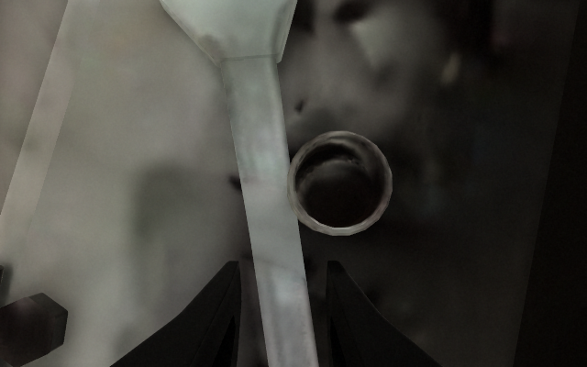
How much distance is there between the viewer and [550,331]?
113 mm

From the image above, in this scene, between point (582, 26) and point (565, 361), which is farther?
point (582, 26)

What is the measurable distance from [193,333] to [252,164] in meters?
0.057

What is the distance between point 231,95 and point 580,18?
10.6 cm

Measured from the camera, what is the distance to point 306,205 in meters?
0.128

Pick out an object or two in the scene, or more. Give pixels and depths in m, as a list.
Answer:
- small metal ring (344, 190): 0.129 m

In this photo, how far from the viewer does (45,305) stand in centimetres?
12.1

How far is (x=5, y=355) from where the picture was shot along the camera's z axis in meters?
0.118

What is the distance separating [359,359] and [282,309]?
52 millimetres

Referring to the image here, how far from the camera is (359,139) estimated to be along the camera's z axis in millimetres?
114

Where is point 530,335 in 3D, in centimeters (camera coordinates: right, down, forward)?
(6.4, 4.1, 12.1)

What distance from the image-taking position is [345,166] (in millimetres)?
130

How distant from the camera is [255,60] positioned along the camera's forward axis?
13.1cm

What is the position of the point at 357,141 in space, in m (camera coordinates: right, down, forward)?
(0.016, -0.011, 0.114)

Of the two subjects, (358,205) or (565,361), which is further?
(358,205)

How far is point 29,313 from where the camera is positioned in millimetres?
119

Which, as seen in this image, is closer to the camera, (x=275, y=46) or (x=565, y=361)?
(x=565, y=361)

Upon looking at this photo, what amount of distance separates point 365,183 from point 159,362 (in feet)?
0.251
